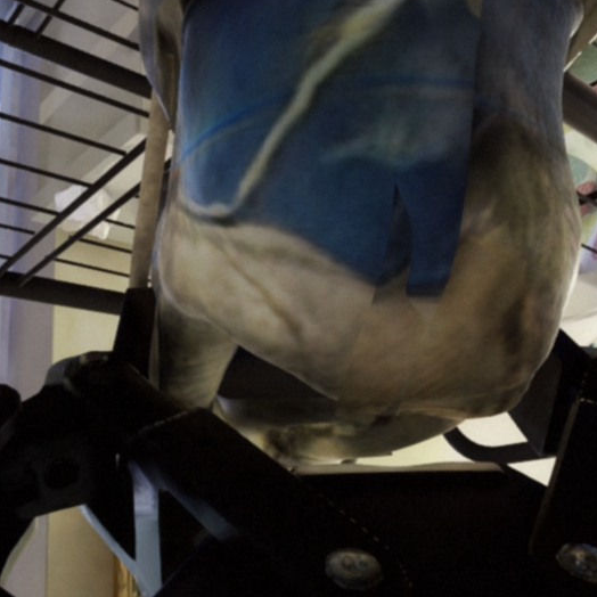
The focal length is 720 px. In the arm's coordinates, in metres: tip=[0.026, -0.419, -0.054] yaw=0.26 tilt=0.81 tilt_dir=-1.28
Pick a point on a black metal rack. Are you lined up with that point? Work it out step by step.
Black metal rack: pixel (101, 300)
Spot straight below the gripper: (302, 198)
Error right in the image ≈ -0.083 m
Error up in the image ≈ -0.258 m
Image right, in the arm's axes = (cos(yaw), sin(yaw)) = (cos(0.26), sin(0.26)) = (0.966, 0.257)
Image up, in the arm's axes = (-sin(yaw), cos(yaw)) = (-0.257, 0.966)
Move = error right × image right + error up × image up = -0.083 × (0.966, 0.257) + (-0.258) × (-0.257, 0.966) = (-0.014, -0.271) m
Target = tip + move = (0.026, -0.419) + (-0.014, -0.271) = (0.012, -0.690) m
Distance to move = √((-0.014)² + (-0.271)²) = 0.271 m
Lined up (within 0.02 m)? 0.271 ≥ 0.02, so no
